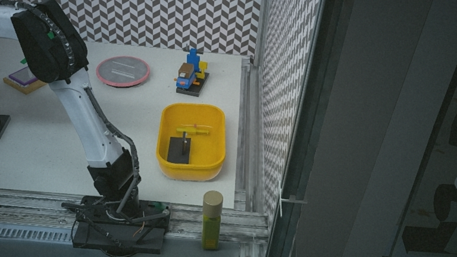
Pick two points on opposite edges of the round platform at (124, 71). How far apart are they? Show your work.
True span ≈ 15.9 cm
Opposite edges: (96, 71), (149, 71)
Span in the image = 149 − 96 = 53 px
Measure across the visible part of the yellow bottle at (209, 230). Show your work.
True span ≈ 3.6 cm
Opposite edges: (201, 230), (219, 232)
Span in the image = √((219 − 201)² + (232 − 230)²) = 18 px
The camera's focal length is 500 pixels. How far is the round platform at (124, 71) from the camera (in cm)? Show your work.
Distance from the camera = focal length × true span ÷ span in the image = 500 × 15.9 ÷ 53 = 150.0 cm
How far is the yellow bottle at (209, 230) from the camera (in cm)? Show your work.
Distance from the camera = focal length × true span ÷ span in the image = 500 × 3.6 ÷ 18 = 100.0 cm
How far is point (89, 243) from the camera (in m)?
1.013
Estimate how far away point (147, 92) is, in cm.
146.7
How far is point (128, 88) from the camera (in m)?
1.476
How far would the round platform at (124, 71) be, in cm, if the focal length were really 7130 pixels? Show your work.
Distance from the camera = focal length × true span ÷ span in the image = 7130 × 15.9 ÷ 53 = 2139.0 cm
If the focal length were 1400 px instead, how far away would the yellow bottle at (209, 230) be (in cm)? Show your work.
Distance from the camera = focal length × true span ÷ span in the image = 1400 × 3.6 ÷ 18 = 280.0 cm
